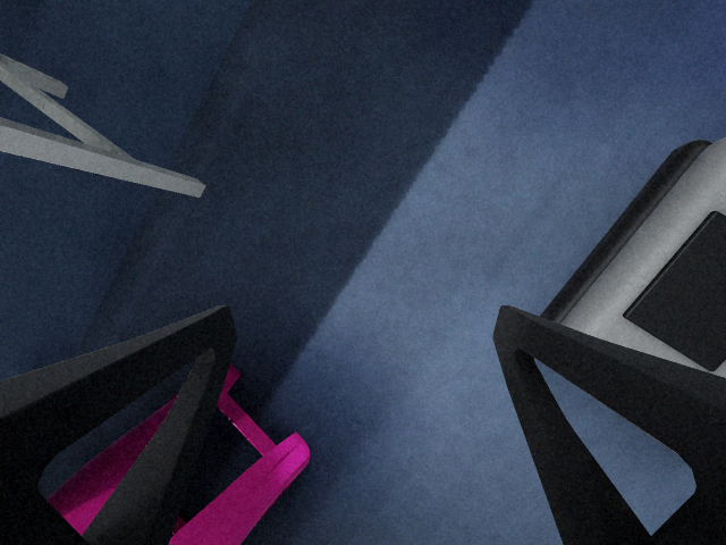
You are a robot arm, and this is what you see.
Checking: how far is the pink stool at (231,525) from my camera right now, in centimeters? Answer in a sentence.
Looking through the camera, the pink stool at (231,525) is about 60.0 centimeters away.
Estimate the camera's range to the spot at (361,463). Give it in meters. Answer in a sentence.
Looking through the camera, the spot at (361,463) is about 0.819 meters away.
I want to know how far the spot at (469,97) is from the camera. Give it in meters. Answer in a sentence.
The range from the camera to the spot at (469,97) is 0.702 meters.
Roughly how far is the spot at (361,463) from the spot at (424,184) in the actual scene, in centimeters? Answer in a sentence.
The vector from the spot at (361,463) to the spot at (424,184) has a length of 74.7 centimeters.
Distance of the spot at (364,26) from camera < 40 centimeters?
No
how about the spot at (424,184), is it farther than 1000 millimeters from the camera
No
